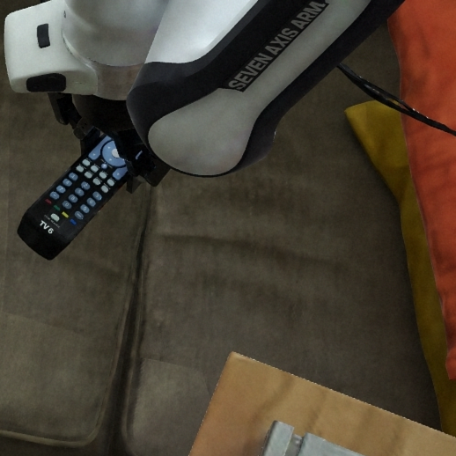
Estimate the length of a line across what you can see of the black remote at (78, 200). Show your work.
Physical size ≈ 4.8 cm
Opposite edges: (57, 179), (94, 216)
Size in the image = √((94 - 57)² + (216 - 179)²) = 52 px
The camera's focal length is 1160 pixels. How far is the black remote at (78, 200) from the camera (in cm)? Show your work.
Distance from the camera = focal length × physical size / size in the image = 1160 × 4.8 / 52 = 107.1 cm
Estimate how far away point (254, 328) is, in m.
1.175
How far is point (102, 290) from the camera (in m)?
1.190
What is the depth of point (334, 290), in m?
1.198
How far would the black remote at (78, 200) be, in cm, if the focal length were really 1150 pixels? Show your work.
Distance from the camera = focal length × physical size / size in the image = 1150 × 4.8 / 52 = 106.2 cm
